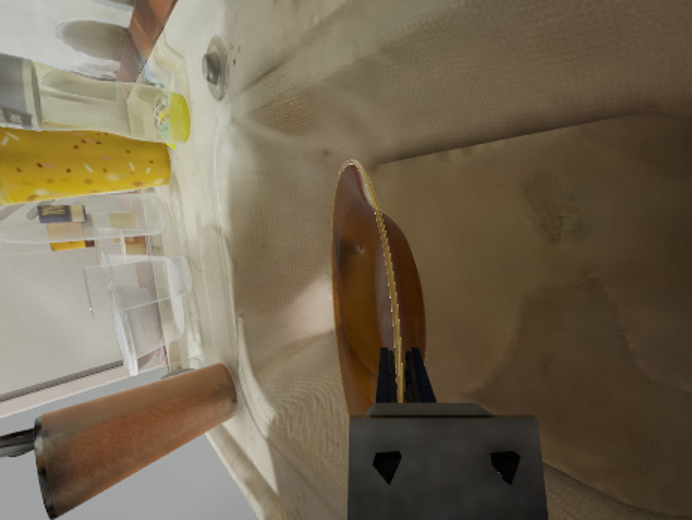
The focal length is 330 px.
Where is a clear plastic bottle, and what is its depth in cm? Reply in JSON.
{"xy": [41, 87], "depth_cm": 29.2}
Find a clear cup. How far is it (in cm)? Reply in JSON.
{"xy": [108, 292], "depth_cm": 40.6}
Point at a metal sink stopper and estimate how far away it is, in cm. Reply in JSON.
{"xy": [214, 77], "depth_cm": 29.1}
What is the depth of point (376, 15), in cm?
15.8
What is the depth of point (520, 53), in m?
0.152
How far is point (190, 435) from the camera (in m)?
0.359
